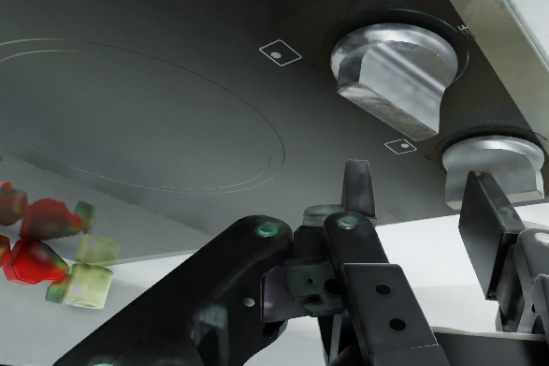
**Question:** What is the distance between the camera and the hob knob located at (x=418, y=78) (mm)?
**Answer:** 173 mm

**Question:** distance gripper fingertips→point (x=190, y=18) (mm)?
**Answer:** 91 mm

**Question:** Tell me how much farther the gripper must advance to line up with point (x=94, y=161). Use mm.
**Answer:** 111 mm

